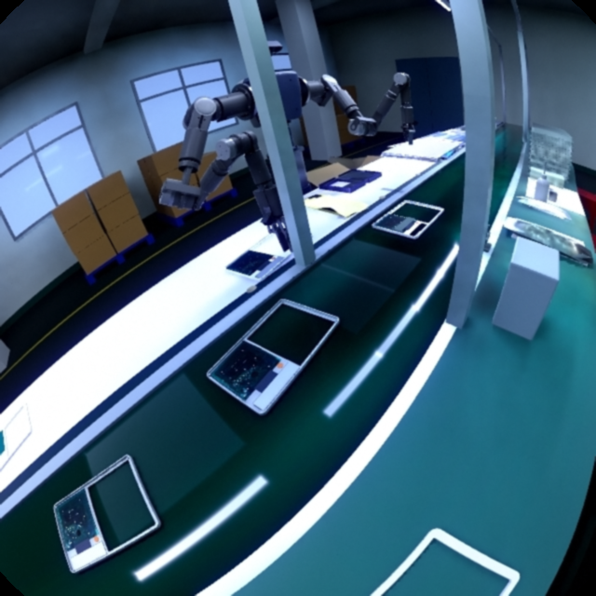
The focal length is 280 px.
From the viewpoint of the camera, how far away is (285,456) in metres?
0.402

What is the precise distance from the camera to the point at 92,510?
32.4 cm

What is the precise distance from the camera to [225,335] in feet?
2.134

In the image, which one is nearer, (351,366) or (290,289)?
(351,366)

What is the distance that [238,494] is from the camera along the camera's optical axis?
360 mm

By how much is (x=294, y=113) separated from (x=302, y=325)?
1.011 metres

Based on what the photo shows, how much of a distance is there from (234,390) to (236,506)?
0.225 m

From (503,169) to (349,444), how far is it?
5.715 ft

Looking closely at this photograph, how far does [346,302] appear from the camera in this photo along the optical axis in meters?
0.655

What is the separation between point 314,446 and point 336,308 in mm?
327

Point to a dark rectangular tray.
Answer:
(358, 177)

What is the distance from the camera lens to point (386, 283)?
0.677 m

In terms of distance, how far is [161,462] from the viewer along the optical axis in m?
0.416

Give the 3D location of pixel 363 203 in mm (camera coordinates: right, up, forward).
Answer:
(257, 371, 1030)

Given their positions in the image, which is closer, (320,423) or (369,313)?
(320,423)

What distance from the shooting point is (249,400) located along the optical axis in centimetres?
49.4

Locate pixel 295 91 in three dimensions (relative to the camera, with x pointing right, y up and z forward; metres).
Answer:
(-0.011, 0.939, 1.030)

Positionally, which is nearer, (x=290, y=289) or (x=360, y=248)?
(x=290, y=289)
